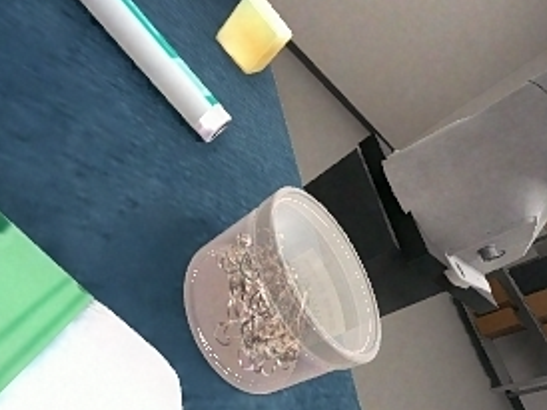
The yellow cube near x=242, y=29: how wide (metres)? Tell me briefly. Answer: In reality, the yellow cube near x=242, y=29 is 0.043 m wide.
